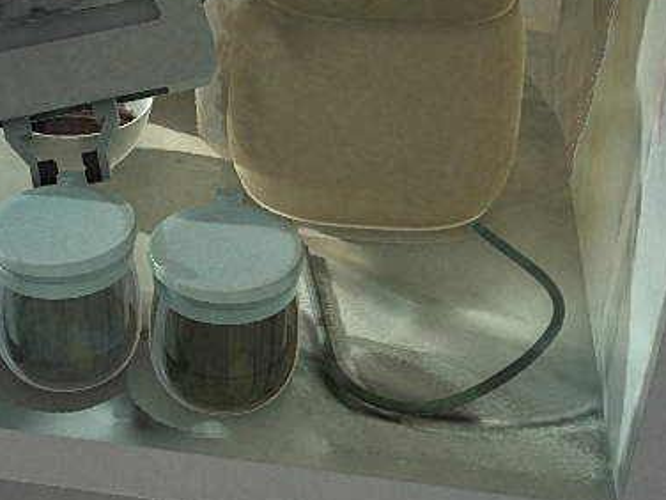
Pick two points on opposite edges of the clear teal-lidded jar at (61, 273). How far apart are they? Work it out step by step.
Real size ≈ 12.1 cm
Edges: (57, 181), (68, 391)
Size in pixels = sqrt((68 - 57)^2 + (391 - 181)^2) = 210 px
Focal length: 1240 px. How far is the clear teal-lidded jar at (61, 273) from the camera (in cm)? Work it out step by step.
Distance from the camera = focal length * real size / size in pixels = 1240 * 12.1 / 210 = 71.4 cm
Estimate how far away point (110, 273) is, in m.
0.675
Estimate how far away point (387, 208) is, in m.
0.839
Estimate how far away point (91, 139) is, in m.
0.851
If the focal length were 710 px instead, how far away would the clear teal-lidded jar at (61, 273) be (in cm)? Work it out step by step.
Distance from the camera = focal length * real size / size in pixels = 710 * 12.1 / 210 = 40.9 cm
